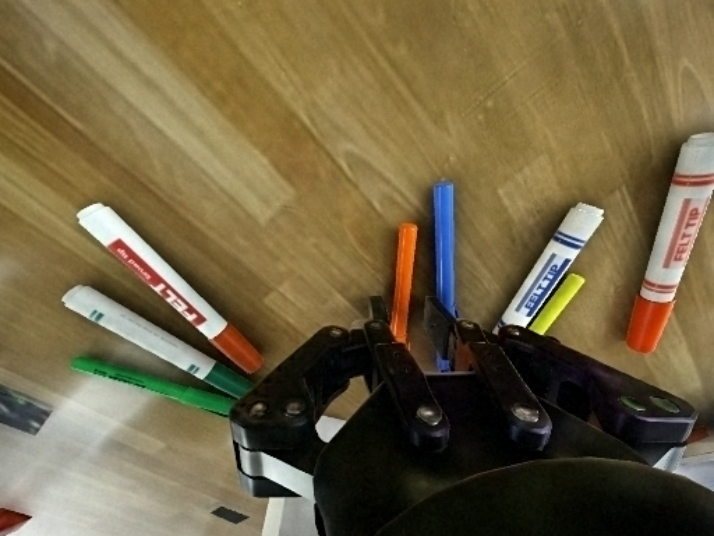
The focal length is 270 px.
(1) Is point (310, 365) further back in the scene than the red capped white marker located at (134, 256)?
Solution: No.
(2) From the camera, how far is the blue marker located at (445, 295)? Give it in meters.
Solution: Roughly 0.162m.
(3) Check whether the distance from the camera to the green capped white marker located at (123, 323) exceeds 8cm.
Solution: Yes.
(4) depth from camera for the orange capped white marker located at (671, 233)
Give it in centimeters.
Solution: It's roughly 14.6cm from the lens.
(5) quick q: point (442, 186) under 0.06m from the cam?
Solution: No.
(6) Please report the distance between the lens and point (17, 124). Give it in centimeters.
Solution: Roughly 12.6cm.
